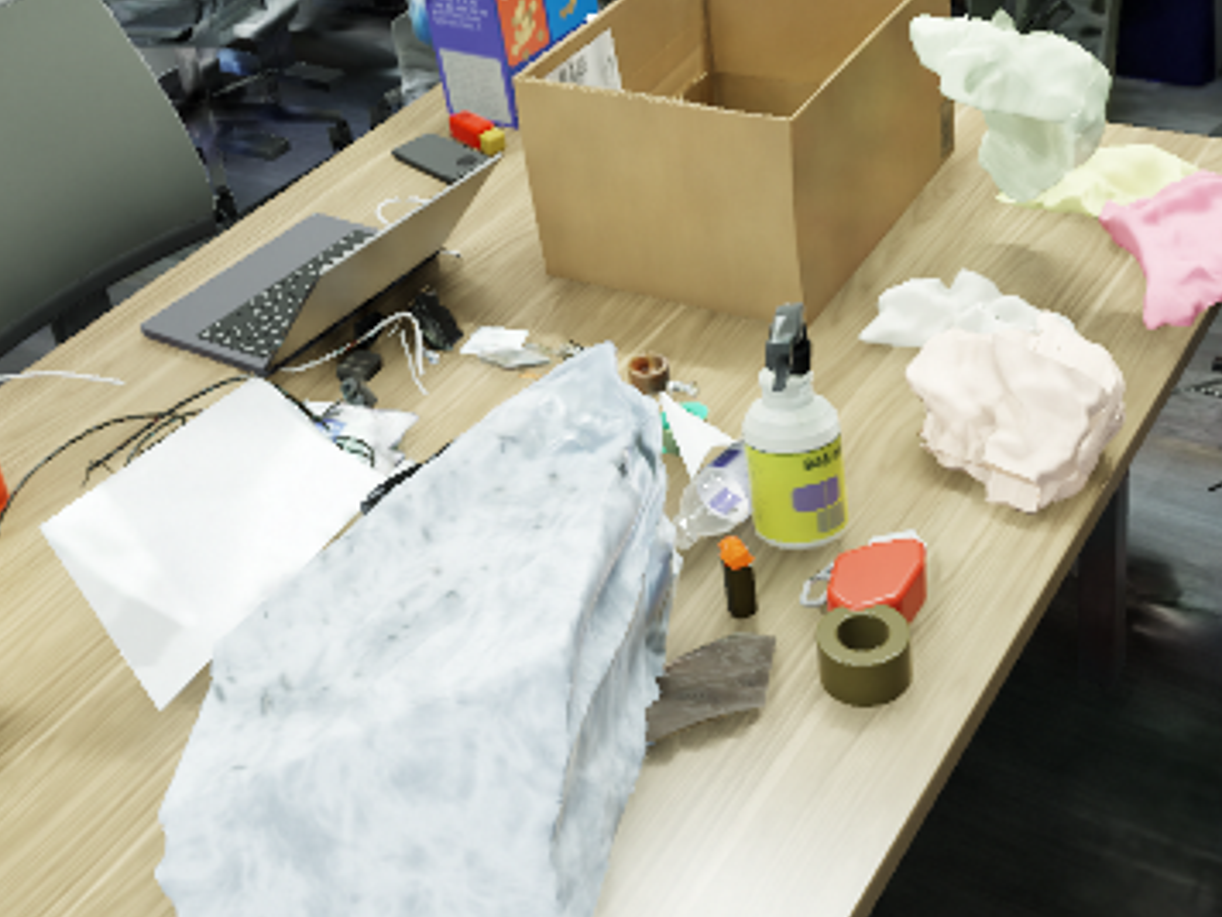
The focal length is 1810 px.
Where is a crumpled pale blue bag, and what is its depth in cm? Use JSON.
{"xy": [341, 825], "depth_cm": 134.8}
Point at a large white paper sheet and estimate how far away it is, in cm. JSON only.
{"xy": [204, 564], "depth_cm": 166.3}
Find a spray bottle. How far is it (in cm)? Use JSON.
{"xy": [791, 455], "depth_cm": 163.5}
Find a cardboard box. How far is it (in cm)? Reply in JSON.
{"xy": [674, 132], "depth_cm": 198.2}
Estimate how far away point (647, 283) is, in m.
2.12
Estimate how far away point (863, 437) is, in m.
1.84
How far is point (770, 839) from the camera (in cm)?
140.2
